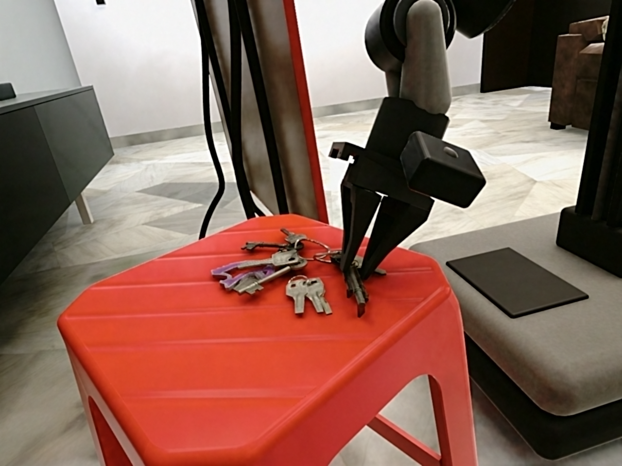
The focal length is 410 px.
Camera distance of the keys located at (351, 283)?
Answer:
328 millimeters
Which is farther away in this picture, the spot at (488, 390) or the spot at (423, 447)?
Answer:
The spot at (488, 390)
Please tell me the depth of the spot at (296, 257) as seen from the camera.
Answer:
381 millimeters
Would you say the spot at (322, 400) sits under 100 millimeters away from the camera? Reply YES or NO.
Answer:
NO
